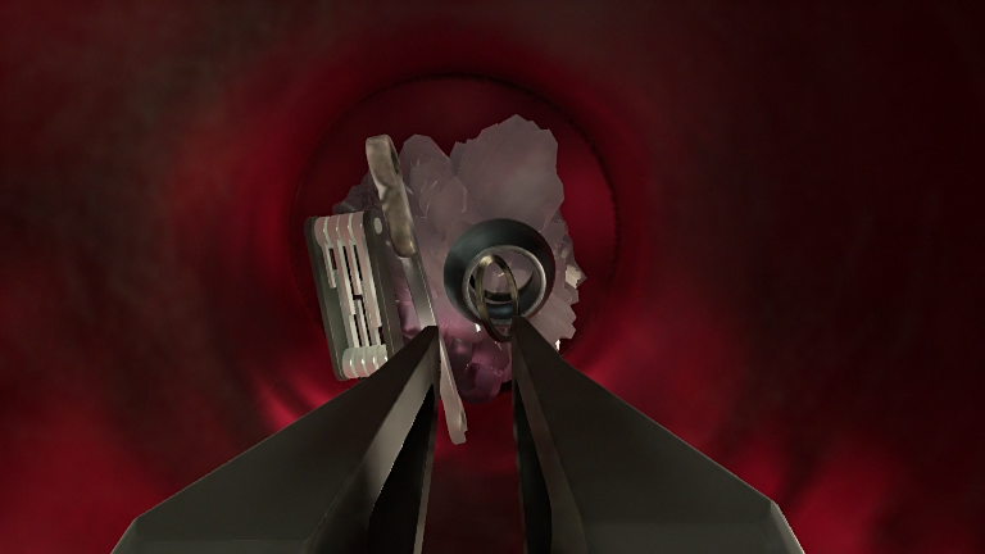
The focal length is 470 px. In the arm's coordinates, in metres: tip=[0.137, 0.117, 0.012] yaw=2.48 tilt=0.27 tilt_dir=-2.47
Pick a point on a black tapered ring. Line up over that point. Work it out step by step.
Black tapered ring: pixel (455, 269)
Where the gripper would land: (470, 275)
Offset right in the image: about -0.005 m
Offset up in the image: about 0.001 m
Image right, in the arm's axes = (cos(yaw), sin(yaw)) = (cos(2.48), sin(2.48)) = (-0.789, 0.614)
Image up, in the arm's axes = (-sin(yaw), cos(yaw)) = (-0.614, -0.789)
Move = offset right * image right + offset up * image up = -0.005 * (-0.789, 0.614) + 0.001 * (-0.614, -0.789) = (0.003, -0.004) m
New position = tip + move = (0.137, 0.117) + (0.003, -0.004) = (0.140, 0.113) m
Distance to move = sqrt(0.003^2 + (-0.004)^2) = 0.005 m
Already lined up (within 0.02 m)? 0.005 < 0.02, so yes
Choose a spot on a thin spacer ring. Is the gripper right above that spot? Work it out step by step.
Thin spacer ring: pixel (491, 335)
Where the gripper would land: (470, 275)
Offset right in the image: about 0.007 m
Offset up in the image: about -0.017 m
Image right, in the arm's axes = (cos(yaw), sin(yaw)) = (cos(2.48), sin(2.48)) = (-0.789, 0.614)
Image up, in the arm's axes = (-sin(yaw), cos(yaw)) = (-0.614, -0.789)
Move = offset right * image right + offset up * image up = 0.007 * (-0.789, 0.614) + (-0.017) * (-0.614, -0.789) = (0.005, 0.018) m
New position = tip + move = (0.137, 0.117) + (0.005, 0.018) = (0.142, 0.135) m
Distance to move = sqrt(0.005^2 + 0.018^2) = 0.019 m
Lined up (within 0.02 m)? 0.019 < 0.02, so yes
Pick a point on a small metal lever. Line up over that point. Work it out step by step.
Small metal lever: pixel (391, 171)
Where the gripper would land: (470, 275)
Offset right in the image: about -0.028 m
Offset up in the image: about 0.038 m
Image right, in the arm's axes = (cos(yaw), sin(yaw)) = (cos(2.48), sin(2.48)) = (-0.789, 0.614)
Image up, in the arm's axes = (-sin(yaw), cos(yaw)) = (-0.614, -0.789)
Move = offset right * image right + offset up * image up = -0.028 * (-0.789, 0.614) + 0.038 * (-0.614, -0.789) = (-0.001, -0.047) m
New position = tip + move = (0.137, 0.117) + (-0.001, -0.047) = (0.136, 0.070) m
Distance to move = sqrt((-0.001)^2 + (-0.047)^2) = 0.047 m
Already lined up (within 0.02 m)? 0.047 >= 0.02, so no
